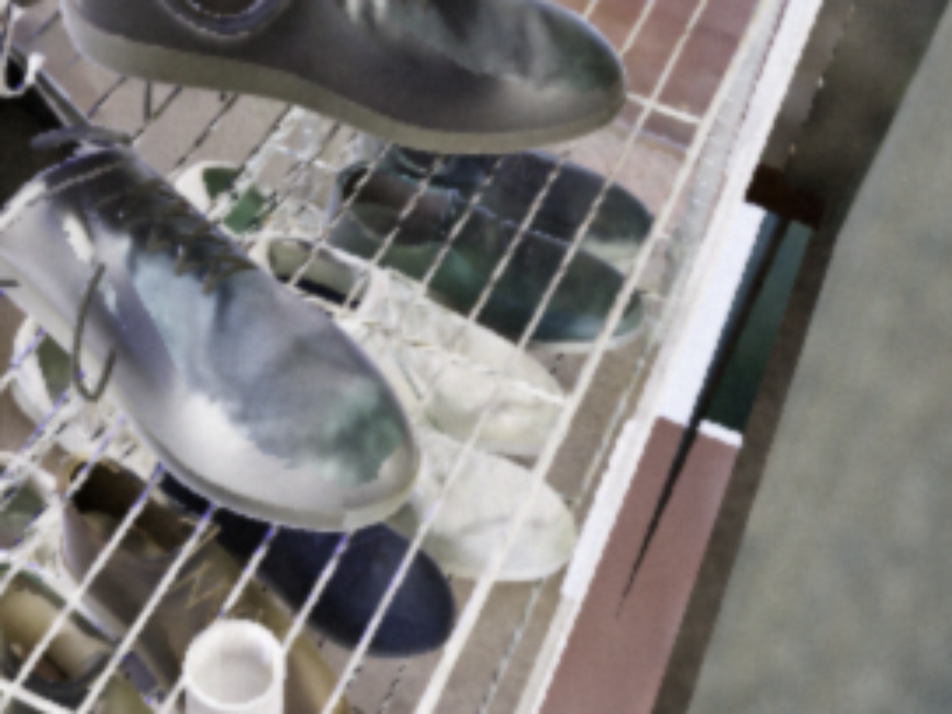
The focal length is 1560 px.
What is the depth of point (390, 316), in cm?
123.8
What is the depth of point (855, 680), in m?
0.686
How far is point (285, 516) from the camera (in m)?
0.687
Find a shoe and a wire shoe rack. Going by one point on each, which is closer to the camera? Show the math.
Shoe: at (71, 215), depth ≈ 68.4 cm
Wire shoe rack: at (215, 673), depth ≈ 35.8 cm
Depths: 35.8 < 68.4
Closer to the camera: wire shoe rack
